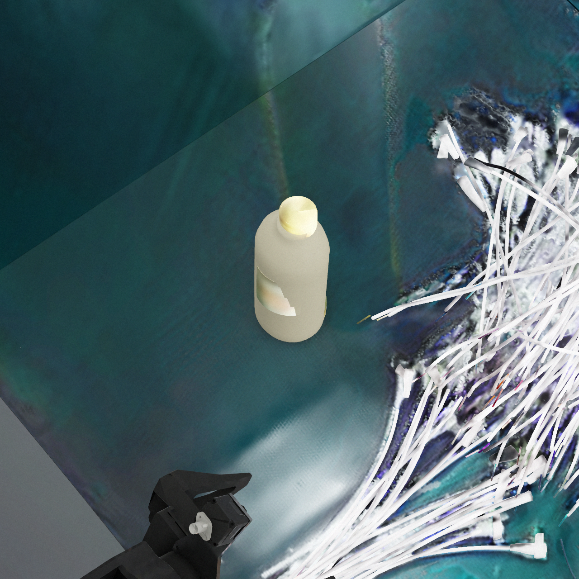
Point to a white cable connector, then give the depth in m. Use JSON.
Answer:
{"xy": [538, 547], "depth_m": 1.493}

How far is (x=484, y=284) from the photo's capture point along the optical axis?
157.2 centimetres

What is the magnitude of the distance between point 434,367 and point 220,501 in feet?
1.157

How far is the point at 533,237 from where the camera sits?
1.590 metres

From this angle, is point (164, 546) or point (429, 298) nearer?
point (164, 546)

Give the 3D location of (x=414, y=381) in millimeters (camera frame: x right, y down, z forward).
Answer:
(104, 77, 1548)

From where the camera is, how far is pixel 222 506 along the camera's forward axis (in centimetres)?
126.0

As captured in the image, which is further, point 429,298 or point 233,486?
point 429,298

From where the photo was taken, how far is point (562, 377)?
5.014 ft

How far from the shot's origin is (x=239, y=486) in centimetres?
141.0

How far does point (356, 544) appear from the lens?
1497mm

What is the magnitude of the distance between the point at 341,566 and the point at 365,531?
0.114 ft

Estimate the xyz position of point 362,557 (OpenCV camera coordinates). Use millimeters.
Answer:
(59, 216, 1494)

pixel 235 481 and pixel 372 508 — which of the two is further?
pixel 372 508

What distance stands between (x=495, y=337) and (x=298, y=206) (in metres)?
0.217

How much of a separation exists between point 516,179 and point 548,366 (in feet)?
0.646

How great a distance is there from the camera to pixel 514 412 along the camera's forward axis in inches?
59.87

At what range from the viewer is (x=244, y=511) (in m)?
1.273
